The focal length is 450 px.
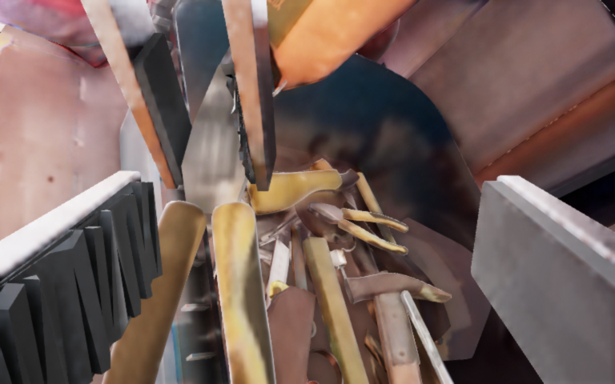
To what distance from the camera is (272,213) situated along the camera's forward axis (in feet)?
1.621

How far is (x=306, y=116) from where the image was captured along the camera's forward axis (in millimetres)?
570

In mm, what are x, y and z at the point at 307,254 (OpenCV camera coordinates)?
(0, 67, 483)

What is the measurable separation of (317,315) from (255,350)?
13.31 inches

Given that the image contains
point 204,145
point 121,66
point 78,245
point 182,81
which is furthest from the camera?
point 182,81

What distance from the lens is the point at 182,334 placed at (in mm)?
229

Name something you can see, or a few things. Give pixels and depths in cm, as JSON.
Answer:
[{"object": "long yellow strip", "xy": [347, 354], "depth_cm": 43.1}, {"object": "yellow tool handle", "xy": [292, 193], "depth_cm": 48.8}]

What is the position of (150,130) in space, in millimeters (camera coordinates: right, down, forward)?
(-48, -19, 139)

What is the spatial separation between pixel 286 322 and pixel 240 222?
0.273m

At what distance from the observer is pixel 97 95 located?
1.508 feet

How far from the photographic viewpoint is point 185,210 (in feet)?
0.455

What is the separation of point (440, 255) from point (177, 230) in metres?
0.447

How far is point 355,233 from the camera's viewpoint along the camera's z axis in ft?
1.726

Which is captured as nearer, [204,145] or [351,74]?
[204,145]

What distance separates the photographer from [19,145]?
1.255 ft

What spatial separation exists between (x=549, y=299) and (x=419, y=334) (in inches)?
17.55

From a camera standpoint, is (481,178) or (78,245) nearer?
(78,245)

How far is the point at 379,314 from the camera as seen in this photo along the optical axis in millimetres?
472
